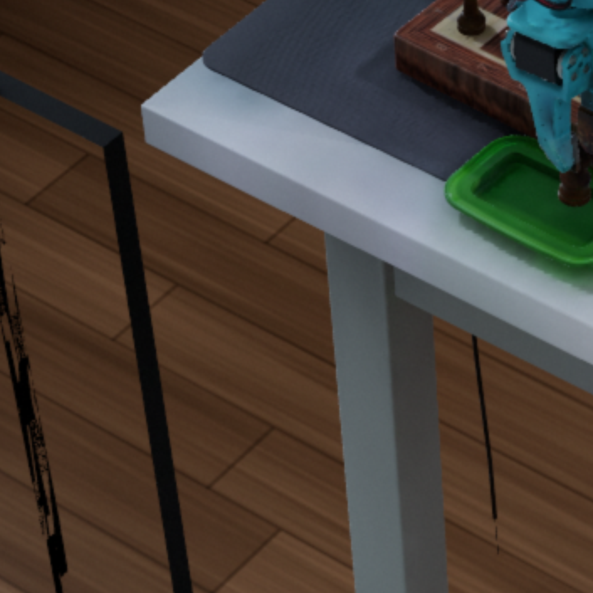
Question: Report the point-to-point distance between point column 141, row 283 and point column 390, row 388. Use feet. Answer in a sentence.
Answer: It's about 0.6 feet.

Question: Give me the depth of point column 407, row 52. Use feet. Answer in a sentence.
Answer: Its depth is about 6.2 feet.

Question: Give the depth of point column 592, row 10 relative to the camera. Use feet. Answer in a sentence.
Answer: It's about 5.6 feet away.

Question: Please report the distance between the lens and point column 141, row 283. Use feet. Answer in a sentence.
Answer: Its depth is about 6.6 feet.

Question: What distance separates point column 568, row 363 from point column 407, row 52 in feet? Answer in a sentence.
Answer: My estimate is 0.7 feet.

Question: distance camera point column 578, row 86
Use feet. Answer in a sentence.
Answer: It's 5.6 feet away.

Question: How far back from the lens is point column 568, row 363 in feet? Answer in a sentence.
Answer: Its depth is about 6.0 feet.

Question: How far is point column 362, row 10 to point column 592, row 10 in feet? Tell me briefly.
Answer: Just about 0.9 feet.

